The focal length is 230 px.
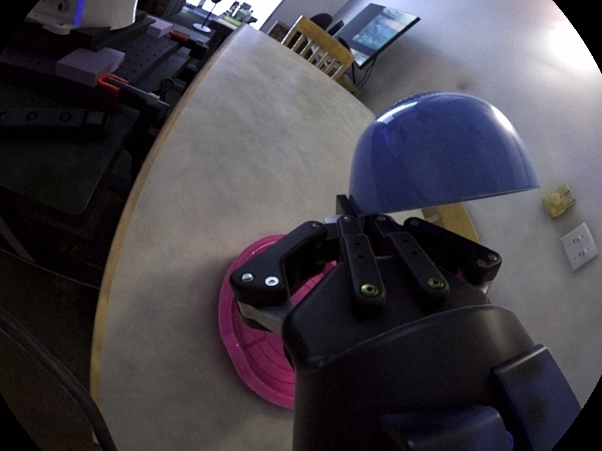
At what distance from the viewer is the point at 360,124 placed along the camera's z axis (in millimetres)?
738

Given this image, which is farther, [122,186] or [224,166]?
[122,186]

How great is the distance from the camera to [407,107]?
11.0cm

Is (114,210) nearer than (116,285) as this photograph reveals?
No

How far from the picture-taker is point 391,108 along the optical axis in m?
0.123

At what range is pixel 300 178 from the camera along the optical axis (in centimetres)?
34.3

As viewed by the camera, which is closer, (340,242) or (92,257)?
(340,242)

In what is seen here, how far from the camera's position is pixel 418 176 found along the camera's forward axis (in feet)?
0.325

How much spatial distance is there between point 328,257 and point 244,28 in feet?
2.849

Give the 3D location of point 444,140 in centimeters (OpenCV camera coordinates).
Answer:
(6.8, -4.0, 9.2)

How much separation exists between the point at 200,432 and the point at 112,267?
0.141m

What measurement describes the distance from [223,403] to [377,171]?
0.640 ft

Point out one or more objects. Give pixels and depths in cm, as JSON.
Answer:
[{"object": "spirit level", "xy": [52, 120], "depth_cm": 12.7}, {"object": "blue bowl", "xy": [425, 140], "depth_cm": 9.7}, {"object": "wooden chair", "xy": [328, 43], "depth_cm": 106.5}]

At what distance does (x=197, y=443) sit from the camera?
4.20 inches

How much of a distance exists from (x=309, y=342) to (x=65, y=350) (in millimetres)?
943

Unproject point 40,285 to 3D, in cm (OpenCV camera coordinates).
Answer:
(-91.5, 21.3, 43.3)

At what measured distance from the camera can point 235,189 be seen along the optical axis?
0.826 ft

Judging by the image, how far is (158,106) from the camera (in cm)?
21.9
